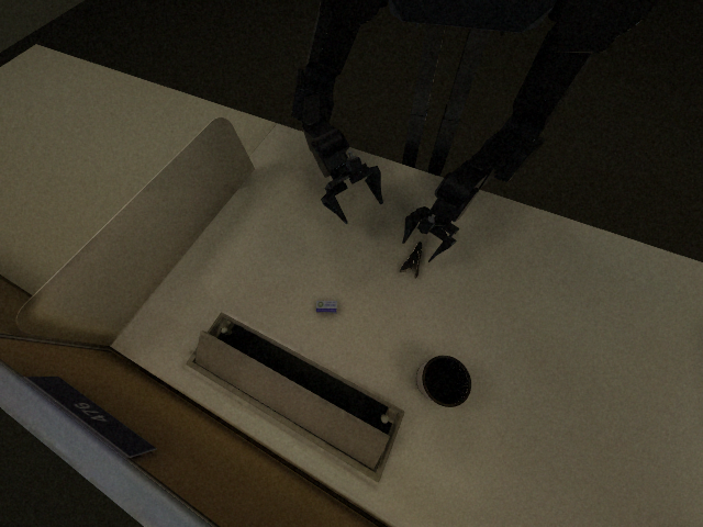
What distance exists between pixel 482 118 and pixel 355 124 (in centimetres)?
93.2

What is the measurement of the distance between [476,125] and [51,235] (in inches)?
91.03

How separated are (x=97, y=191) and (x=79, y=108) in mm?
475

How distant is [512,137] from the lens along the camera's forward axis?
2.221ft

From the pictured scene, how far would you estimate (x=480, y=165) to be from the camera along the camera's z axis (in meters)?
0.59

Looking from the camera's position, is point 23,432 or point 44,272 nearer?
point 44,272

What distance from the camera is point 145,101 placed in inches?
41.12

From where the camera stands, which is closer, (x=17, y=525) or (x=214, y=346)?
(x=214, y=346)

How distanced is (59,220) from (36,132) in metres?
0.48

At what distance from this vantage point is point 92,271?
562mm

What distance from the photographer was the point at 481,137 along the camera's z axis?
74.52 inches

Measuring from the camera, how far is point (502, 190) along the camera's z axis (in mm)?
1702

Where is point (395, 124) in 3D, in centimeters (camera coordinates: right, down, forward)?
(32.8, -102.3, 198.6)

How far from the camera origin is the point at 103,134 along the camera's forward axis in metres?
0.98

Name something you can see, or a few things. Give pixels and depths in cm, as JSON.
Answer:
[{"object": "cup", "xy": [434, 382], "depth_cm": 59.4}, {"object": "cable tray", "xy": [313, 418], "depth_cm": 55.9}]

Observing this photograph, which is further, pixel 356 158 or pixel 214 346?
pixel 214 346

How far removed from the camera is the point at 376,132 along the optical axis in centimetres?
196.3

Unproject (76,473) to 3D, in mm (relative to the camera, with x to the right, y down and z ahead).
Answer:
(-1216, 930, 1192)
